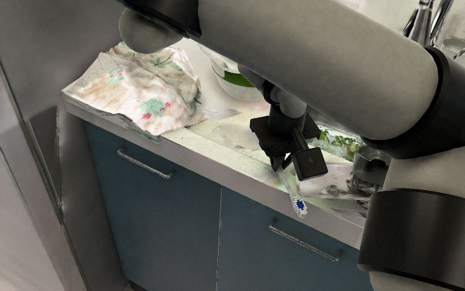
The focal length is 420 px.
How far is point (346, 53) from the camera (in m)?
0.269
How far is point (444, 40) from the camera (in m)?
1.017
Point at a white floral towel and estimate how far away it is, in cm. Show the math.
Position in the image: (109, 94)
Opposite edges: (95, 60), (202, 111)
Size in the image = √((202 − 95)² + (111 − 60)²) = 119 px
Real size ≈ 26.3 cm
Depth = focal length × real size / size in the image = 420 × 26.3 / 119 = 92.8 cm
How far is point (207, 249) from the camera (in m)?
1.066
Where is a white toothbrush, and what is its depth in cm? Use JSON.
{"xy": [299, 210], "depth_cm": 67.2}
